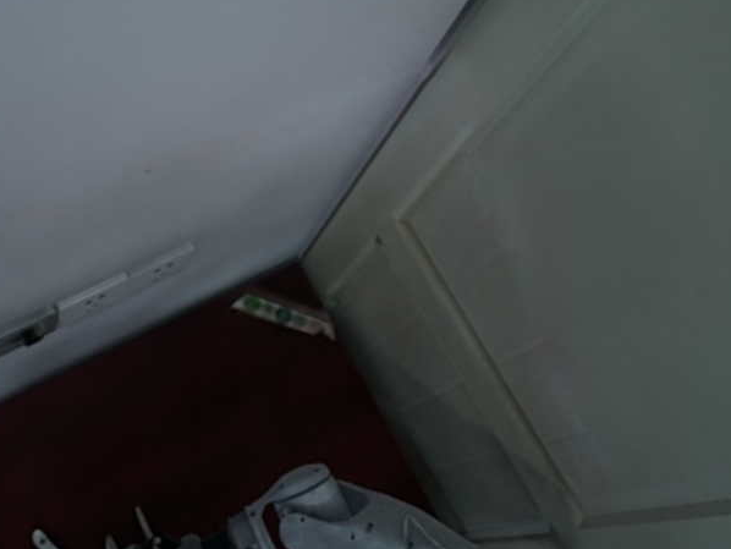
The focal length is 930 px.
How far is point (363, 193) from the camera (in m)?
1.214
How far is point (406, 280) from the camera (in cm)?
121.5
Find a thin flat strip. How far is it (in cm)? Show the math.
Pixel: (275, 316)
Opposite edges: (236, 302), (333, 329)
Span in the image = √((333 − 236)² + (329 − 302)²) = 101 px
True span ≈ 15.6 cm
Distance = focal length × true span ÷ span in the image = 930 × 15.6 ÷ 101 = 143.6 cm
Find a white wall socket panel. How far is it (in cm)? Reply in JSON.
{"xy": [119, 284], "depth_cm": 105.1}
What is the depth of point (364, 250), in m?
1.289
